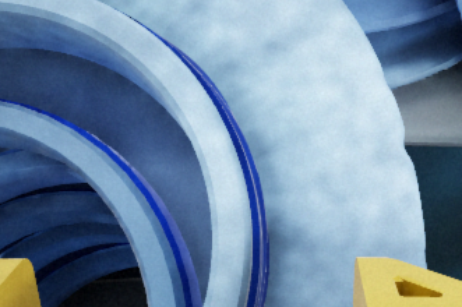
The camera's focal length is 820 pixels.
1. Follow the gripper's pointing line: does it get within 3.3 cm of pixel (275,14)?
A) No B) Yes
B)
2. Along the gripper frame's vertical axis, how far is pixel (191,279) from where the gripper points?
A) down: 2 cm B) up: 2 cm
A)
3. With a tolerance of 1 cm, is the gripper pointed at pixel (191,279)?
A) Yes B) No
B)
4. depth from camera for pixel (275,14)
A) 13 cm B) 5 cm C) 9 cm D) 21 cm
A)
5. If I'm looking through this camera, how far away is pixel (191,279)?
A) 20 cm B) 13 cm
B)
